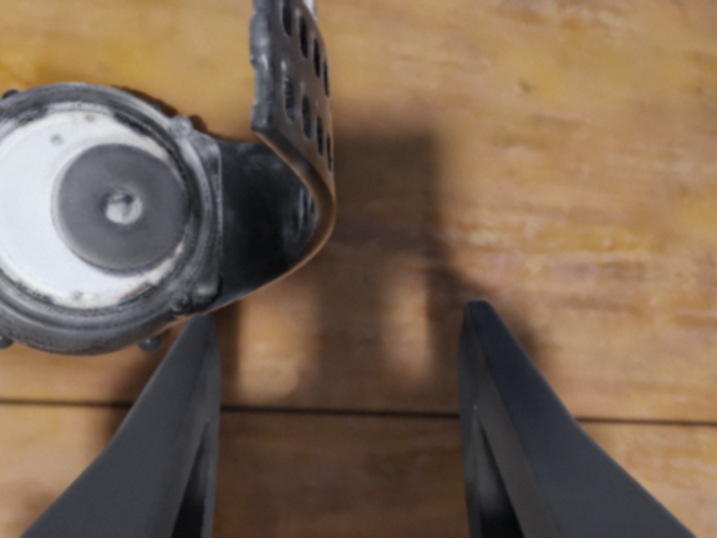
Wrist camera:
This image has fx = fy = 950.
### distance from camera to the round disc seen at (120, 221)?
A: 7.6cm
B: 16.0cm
B

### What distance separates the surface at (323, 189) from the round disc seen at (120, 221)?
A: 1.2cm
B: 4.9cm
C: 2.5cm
B

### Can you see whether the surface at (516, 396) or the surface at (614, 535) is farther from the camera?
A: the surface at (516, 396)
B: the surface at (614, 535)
A

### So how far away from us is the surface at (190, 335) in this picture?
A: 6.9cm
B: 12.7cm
B

